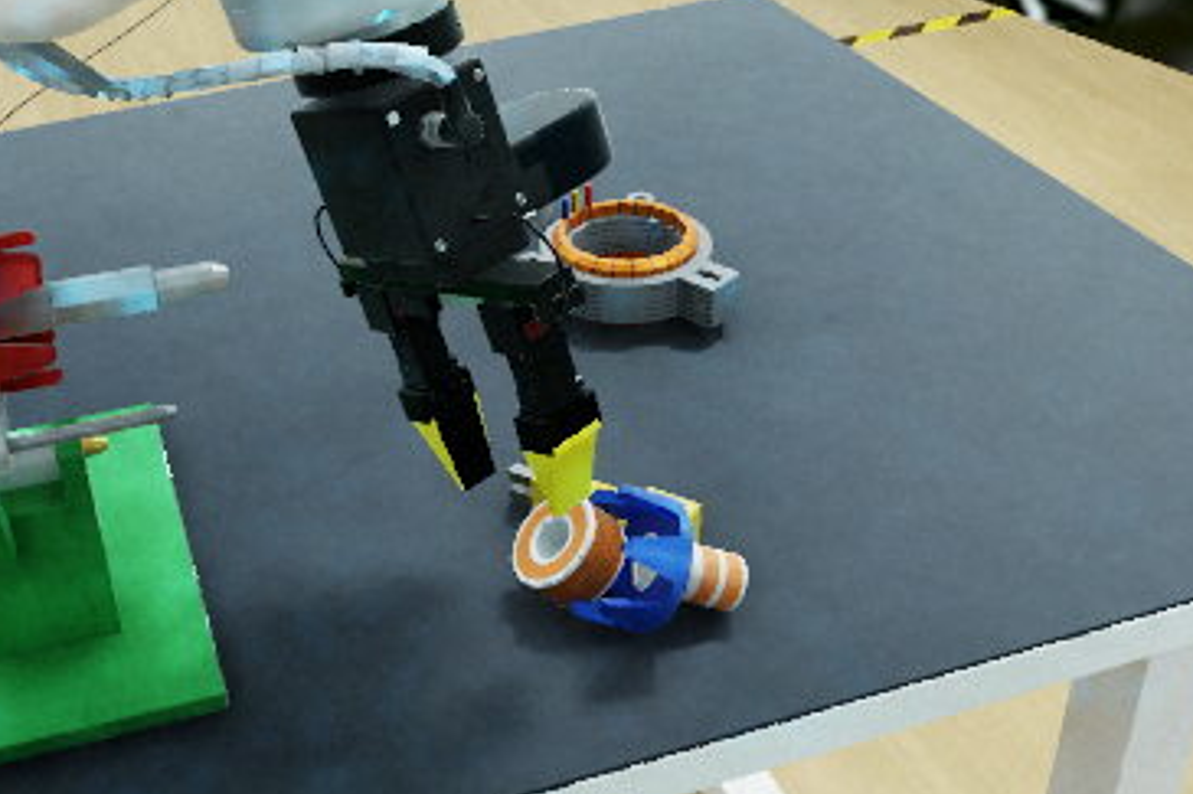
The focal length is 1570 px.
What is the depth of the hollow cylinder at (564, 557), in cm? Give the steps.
Real span ≈ 4.3 cm
Edges: (540, 594), (597, 508)
Span in pixels = sqrt((597 - 540)^2 + (594 - 508)^2) = 103 px
Depth = focal length * real span / span in pixels = 1570 * 4.3 / 103 = 65.5 cm
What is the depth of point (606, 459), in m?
0.755
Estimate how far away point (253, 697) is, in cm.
63.8
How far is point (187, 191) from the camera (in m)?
1.034
